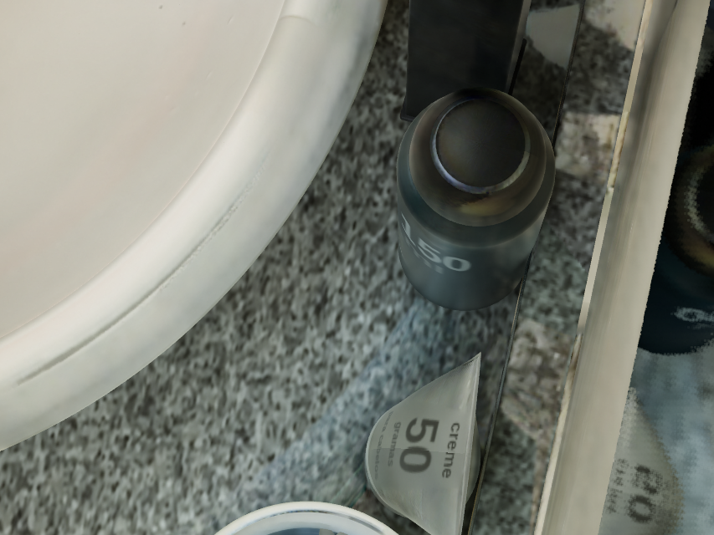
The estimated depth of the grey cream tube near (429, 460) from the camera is 84.9 cm.
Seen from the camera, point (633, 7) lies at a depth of 88.9 cm.
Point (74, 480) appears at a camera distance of 94.0 cm.
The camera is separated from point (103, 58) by 90.5 cm.
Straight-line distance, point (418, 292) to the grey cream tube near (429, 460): 10.6 cm.
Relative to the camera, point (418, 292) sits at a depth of 94.3 cm.
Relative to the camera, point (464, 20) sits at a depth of 79.3 cm.
